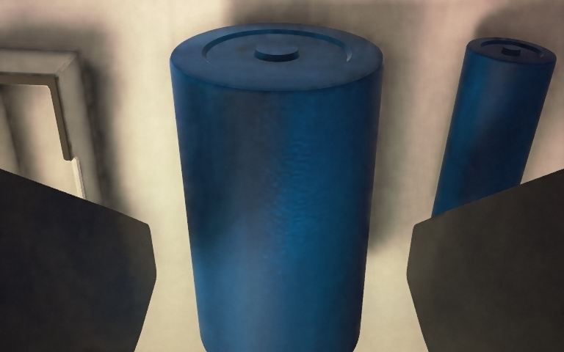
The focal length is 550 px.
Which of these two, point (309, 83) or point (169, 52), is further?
point (169, 52)

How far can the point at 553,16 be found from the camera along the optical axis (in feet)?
0.32

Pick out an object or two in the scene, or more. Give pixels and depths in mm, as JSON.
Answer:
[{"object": "thin blue cylinder", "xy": [497, 78], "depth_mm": 89}, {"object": "large blue cylinder", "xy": [237, 90], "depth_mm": 72}]

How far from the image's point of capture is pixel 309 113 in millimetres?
73

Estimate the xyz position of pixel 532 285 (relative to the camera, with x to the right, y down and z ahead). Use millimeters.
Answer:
(24, 10, 52)

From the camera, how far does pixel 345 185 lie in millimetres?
82

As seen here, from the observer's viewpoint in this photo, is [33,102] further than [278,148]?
Yes

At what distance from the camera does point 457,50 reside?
0.10 meters

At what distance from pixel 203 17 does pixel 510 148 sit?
0.191 ft

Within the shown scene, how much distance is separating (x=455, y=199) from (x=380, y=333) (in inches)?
1.96

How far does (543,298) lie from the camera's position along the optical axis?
50 millimetres

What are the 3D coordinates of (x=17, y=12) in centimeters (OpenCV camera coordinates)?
(-4.7, -2.9, 9.8)

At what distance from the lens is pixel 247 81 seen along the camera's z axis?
2.88 inches

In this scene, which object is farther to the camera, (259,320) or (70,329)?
(259,320)

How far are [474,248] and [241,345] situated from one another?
0.05 meters

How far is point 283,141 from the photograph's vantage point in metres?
0.07

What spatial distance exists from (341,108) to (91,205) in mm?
34

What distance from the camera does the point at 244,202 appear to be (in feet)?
0.26
